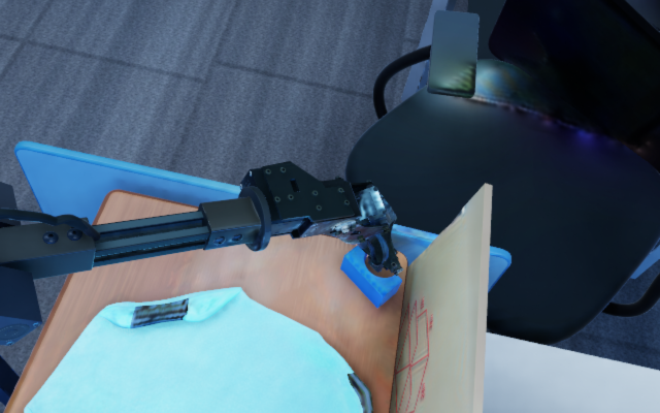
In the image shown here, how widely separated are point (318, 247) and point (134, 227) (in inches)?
11.49

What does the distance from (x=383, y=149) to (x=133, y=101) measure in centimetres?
83.0

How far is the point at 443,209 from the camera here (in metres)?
1.052

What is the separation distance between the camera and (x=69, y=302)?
24.48 inches

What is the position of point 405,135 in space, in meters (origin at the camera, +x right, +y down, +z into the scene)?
(0.134, -0.125, 1.127)

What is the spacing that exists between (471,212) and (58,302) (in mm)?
405

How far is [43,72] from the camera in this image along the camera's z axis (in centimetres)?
166.3

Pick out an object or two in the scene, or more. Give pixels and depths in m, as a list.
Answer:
- blue block [389,286]: 0.642 m

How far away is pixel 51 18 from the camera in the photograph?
5.810ft

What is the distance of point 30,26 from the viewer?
5.723 feet

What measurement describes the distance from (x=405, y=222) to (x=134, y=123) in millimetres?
882

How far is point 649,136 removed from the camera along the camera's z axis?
1137 mm

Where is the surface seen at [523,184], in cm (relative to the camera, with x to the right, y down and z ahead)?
(33.4, -3.8, 110.1)

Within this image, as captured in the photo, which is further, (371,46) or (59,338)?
(371,46)

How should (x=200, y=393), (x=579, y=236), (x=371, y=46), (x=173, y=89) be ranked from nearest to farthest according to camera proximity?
(x=200, y=393)
(x=579, y=236)
(x=173, y=89)
(x=371, y=46)

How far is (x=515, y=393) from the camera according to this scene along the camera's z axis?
74.7 cm

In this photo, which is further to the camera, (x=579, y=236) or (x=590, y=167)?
(x=590, y=167)

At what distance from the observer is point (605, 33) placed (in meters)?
1.087
